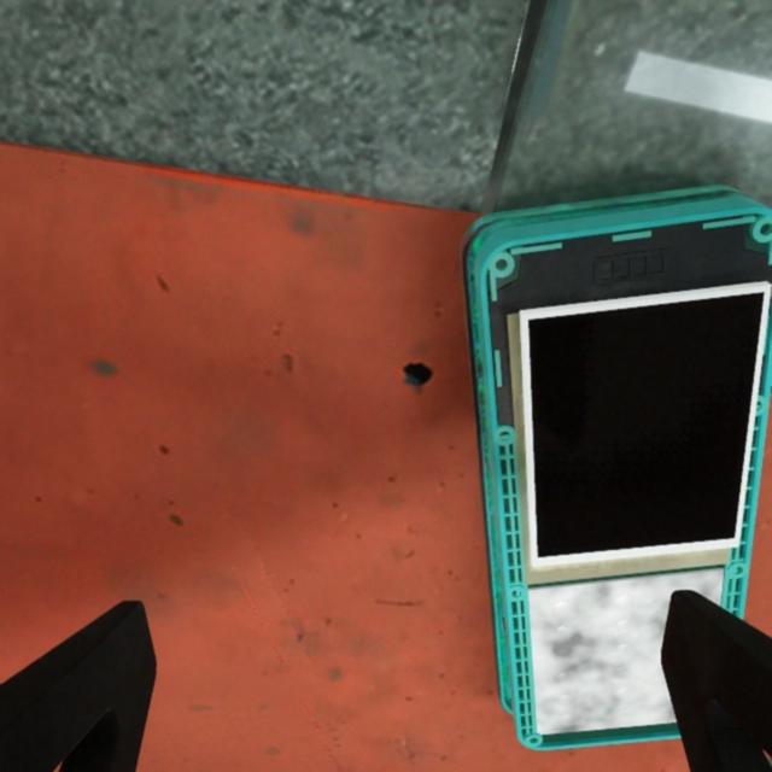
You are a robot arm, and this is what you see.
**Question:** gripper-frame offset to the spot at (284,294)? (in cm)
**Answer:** The fingertips will meet the spot at (284,294) after a gripper-frame move of 2.2 centimeters to the left, 3.6 centimeters up and 4.7 centimeters forward.

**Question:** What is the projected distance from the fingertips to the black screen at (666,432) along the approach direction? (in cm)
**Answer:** Looks like 3.0 centimeters.

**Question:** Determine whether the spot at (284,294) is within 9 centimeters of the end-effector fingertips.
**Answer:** yes

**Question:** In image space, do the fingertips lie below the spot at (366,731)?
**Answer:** No.

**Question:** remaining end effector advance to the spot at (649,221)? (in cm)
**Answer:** The spot at (649,221): 3.1 centimeters.

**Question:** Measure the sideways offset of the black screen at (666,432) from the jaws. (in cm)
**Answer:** 4.6 centimeters to the right to line up with the black screen at (666,432).

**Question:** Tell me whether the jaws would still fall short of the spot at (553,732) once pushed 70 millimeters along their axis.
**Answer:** no

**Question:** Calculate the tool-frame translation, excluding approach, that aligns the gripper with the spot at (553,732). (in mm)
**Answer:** Aligning the claw with the spot at (553,732) in gripper coordinates takes 36 millimeters to the right and 66 millimeters down.

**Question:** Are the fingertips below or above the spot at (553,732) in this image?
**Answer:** In the image, the fingertips are above the spot at (553,732).

